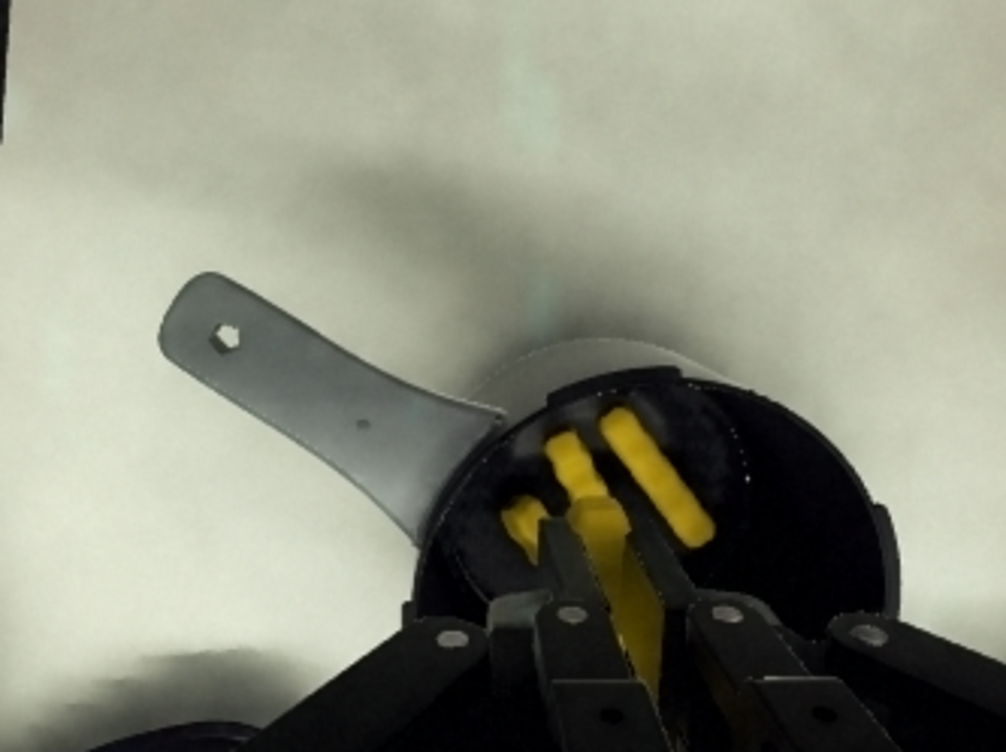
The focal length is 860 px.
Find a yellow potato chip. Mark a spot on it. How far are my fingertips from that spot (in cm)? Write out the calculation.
Where the fingertips would meet: at (594, 567), depth ≈ 17.1 cm
Yellow potato chip: at (675, 502), depth ≈ 26.1 cm
Forward = object depth - fingertip depth = 26.1 - 17.1 = 9.0 cm
Right of the fingertips ≈ 3.9 cm
Down from the fingertips ≈ -0.1 cm
Distance = sqrt(forward^2 + right^2 + down^2) = sqrt(9.0^2 + 3.9^2 + (-0.1)^2) = 9.8 cm
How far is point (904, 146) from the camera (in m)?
0.259
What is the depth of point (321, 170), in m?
0.252
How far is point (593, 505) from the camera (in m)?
0.162
